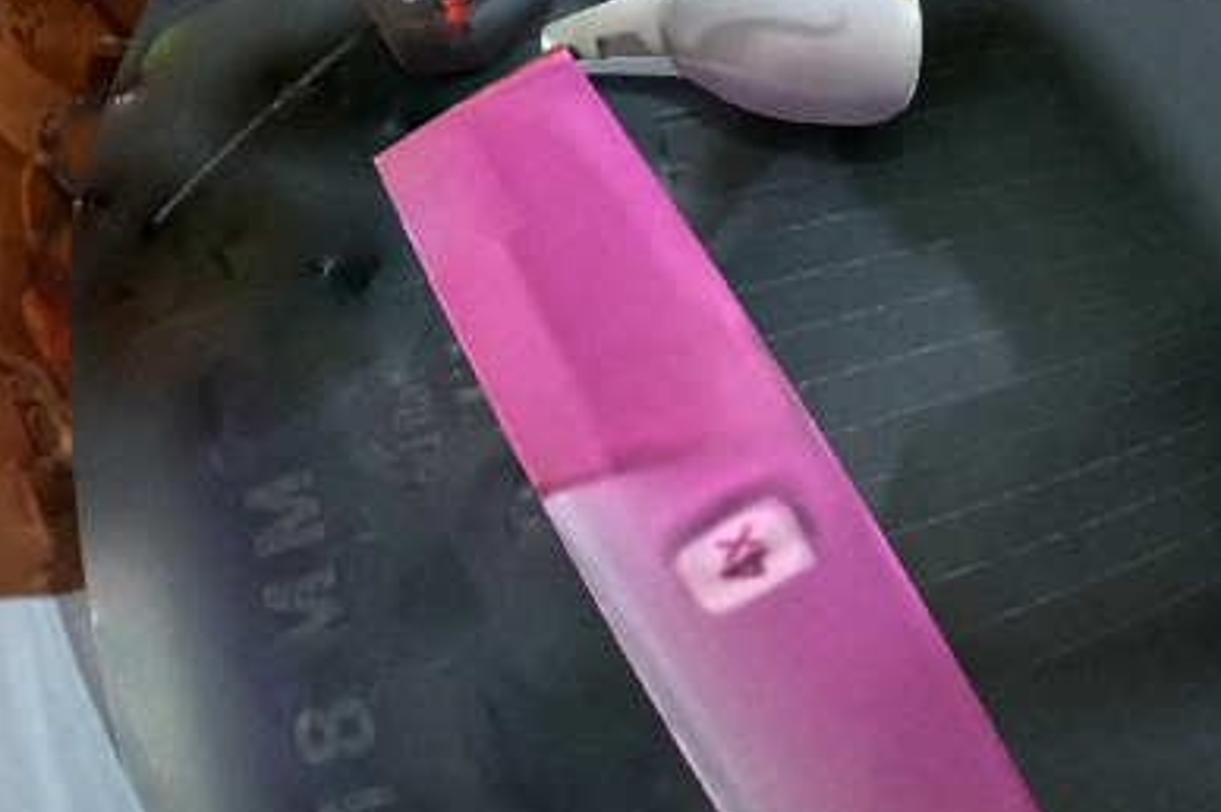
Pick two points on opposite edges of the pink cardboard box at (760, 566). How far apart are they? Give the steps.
Physical size ≈ 5.3 cm
Edges: (621, 648), (865, 506)
Size in the image = √((865 - 621)² + (648 - 506)²) = 282 px
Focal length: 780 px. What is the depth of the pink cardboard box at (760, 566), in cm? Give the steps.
Depth = focal length × physical size / size in the image = 780 × 5.3 / 282 = 14.7 cm
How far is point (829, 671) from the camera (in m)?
0.137
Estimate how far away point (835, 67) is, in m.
0.249
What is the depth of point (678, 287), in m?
0.152
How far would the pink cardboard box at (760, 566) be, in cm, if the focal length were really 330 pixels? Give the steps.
Depth = focal length × physical size / size in the image = 330 × 5.3 / 282 = 6.2 cm
